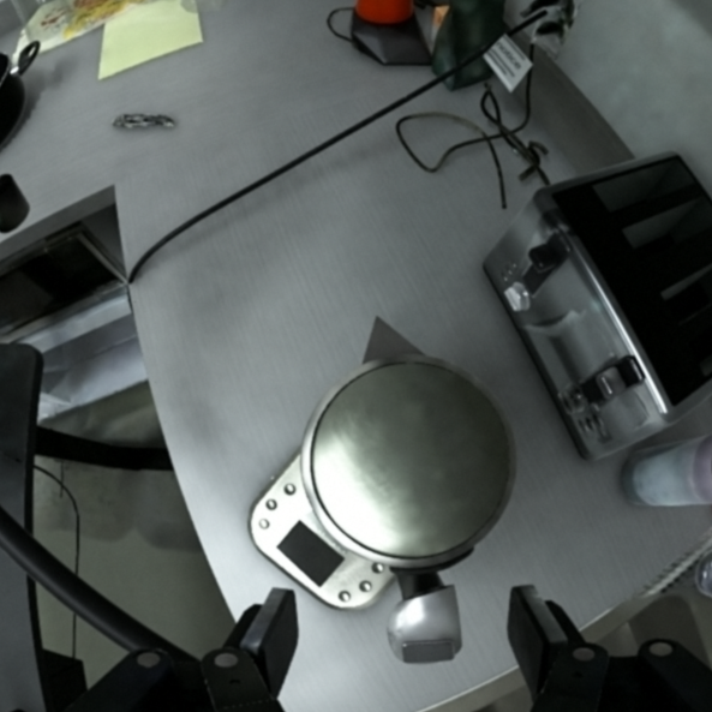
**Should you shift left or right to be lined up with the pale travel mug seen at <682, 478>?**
Right

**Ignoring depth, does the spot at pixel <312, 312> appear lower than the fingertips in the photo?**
No

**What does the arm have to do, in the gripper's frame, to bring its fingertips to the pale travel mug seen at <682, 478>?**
Right: 265 mm, down: 38 mm, forward: 222 mm

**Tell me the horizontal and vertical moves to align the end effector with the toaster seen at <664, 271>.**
Right: 238 mm, up: 152 mm

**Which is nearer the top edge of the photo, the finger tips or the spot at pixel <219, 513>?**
The spot at pixel <219, 513>

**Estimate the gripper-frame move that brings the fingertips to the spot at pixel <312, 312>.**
Left: 95 mm, up: 132 mm, forward: 375 mm

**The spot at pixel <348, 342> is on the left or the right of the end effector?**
Left

